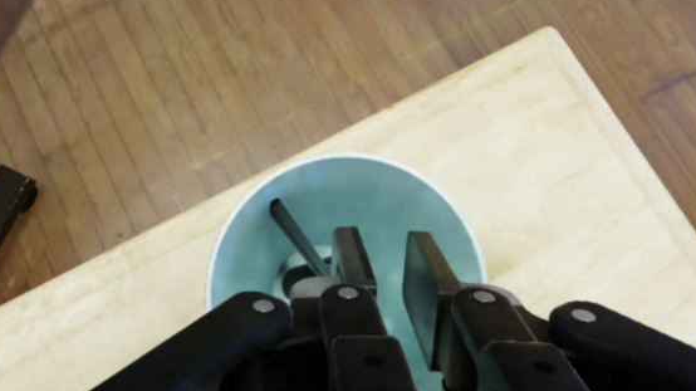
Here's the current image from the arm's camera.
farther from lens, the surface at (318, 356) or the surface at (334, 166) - the surface at (334, 166)
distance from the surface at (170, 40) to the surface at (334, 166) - 118 centimeters
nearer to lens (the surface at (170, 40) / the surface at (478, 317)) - the surface at (478, 317)
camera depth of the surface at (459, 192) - 33 centimeters
